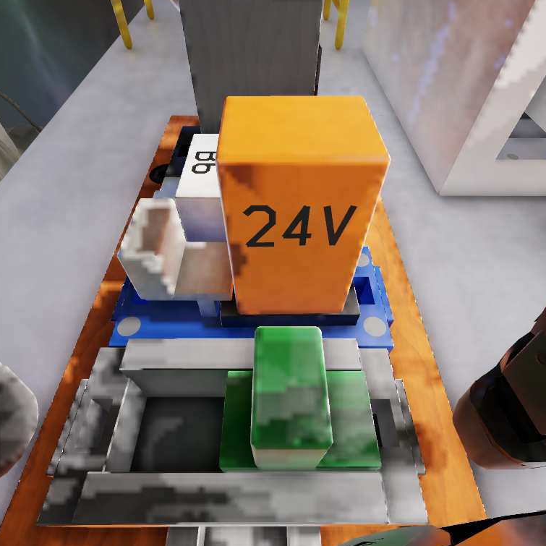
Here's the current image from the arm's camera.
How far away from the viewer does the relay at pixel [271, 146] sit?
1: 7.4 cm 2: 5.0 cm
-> 2
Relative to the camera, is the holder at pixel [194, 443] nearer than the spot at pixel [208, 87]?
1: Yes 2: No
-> 1
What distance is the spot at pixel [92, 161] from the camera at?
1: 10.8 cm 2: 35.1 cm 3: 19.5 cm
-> 3
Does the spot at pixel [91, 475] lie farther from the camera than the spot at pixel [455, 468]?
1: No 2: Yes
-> 1
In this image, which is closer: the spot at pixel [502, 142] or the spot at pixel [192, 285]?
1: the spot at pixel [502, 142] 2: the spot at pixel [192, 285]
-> 2
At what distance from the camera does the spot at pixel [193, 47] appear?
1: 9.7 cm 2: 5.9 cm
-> 1
